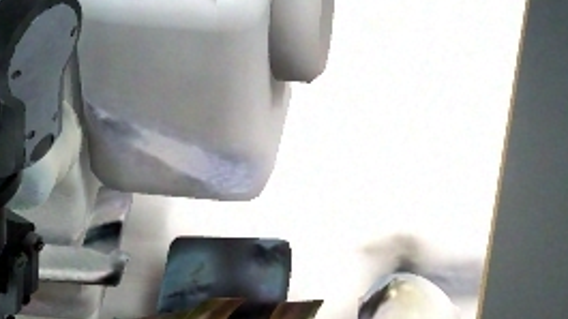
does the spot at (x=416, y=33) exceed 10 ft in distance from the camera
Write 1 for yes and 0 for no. 0
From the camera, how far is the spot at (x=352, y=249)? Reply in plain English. The spot at (x=352, y=249) appears at a camera distance of 5.4 ft.
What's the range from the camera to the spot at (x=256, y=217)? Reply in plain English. Looking through the camera, the spot at (x=256, y=217) is about 5.4 ft away.
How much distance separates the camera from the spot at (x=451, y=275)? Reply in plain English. The photo places the spot at (x=451, y=275) at a depth of 5.3 ft.
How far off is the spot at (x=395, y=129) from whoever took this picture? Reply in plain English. The camera's distance to the spot at (x=395, y=129) comes out to 5.6 ft.
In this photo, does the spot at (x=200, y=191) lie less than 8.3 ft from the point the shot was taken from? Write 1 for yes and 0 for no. 1
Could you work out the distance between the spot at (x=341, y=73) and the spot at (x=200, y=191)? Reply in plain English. The distance of the spot at (x=341, y=73) from the spot at (x=200, y=191) is about 0.8 ft.
